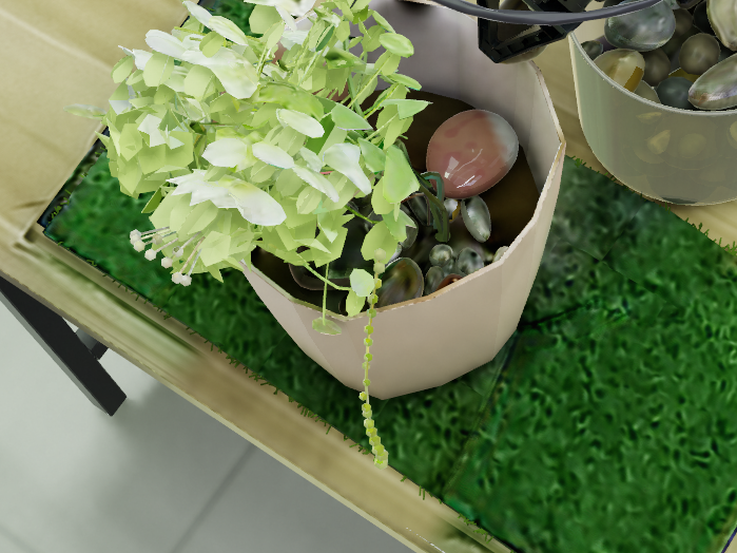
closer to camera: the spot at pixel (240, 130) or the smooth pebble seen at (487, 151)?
The spot at pixel (240, 130)
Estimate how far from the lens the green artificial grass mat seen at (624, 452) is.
0.974 metres
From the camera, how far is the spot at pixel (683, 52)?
0.993 metres
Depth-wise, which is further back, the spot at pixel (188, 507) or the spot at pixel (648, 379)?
The spot at pixel (188, 507)
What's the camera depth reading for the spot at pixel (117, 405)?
1.826 metres
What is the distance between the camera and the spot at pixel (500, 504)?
0.972 metres
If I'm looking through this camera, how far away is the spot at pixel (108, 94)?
1.130 metres
